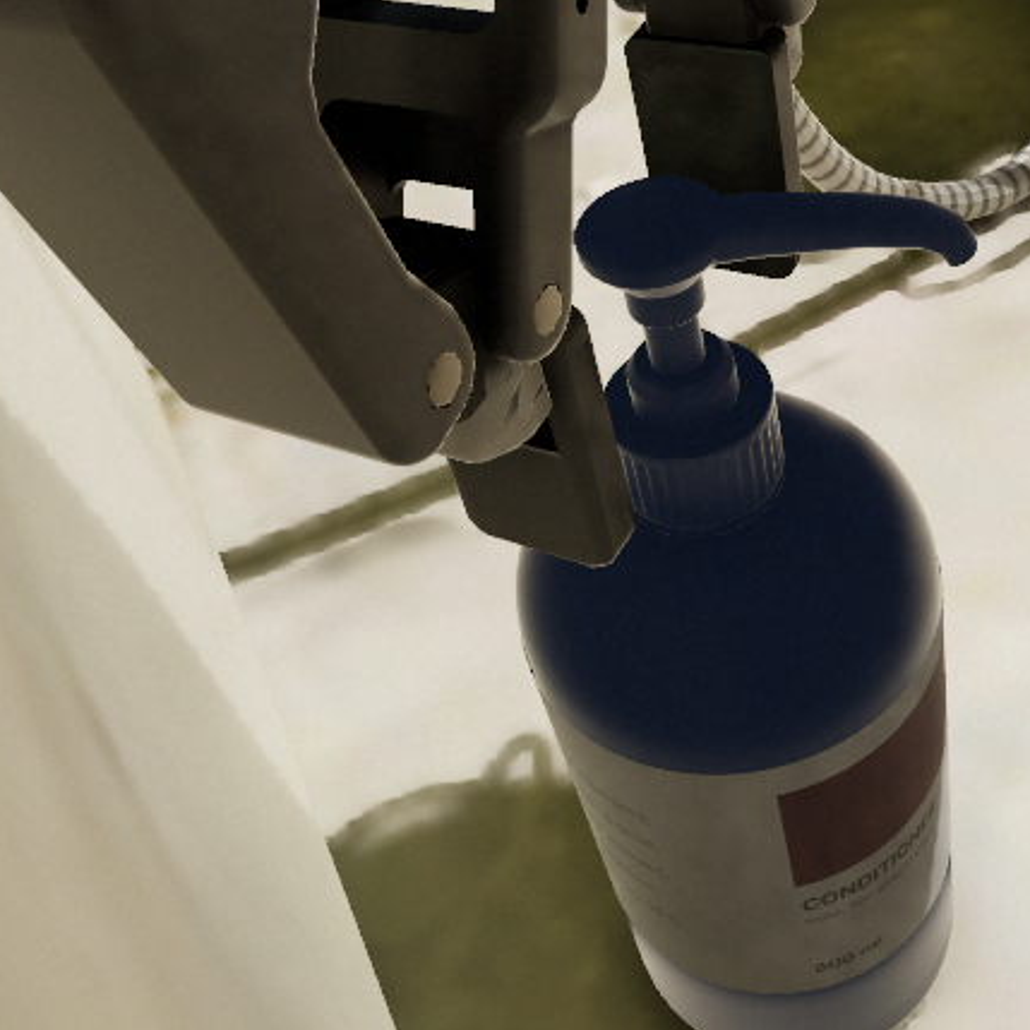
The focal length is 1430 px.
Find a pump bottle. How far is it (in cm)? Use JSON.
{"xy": [771, 747], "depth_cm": 21.5}
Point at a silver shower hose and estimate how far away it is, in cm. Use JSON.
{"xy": [834, 166], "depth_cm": 41.8}
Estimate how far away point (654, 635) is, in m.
0.213
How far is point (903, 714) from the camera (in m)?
0.227
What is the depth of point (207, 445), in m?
0.476
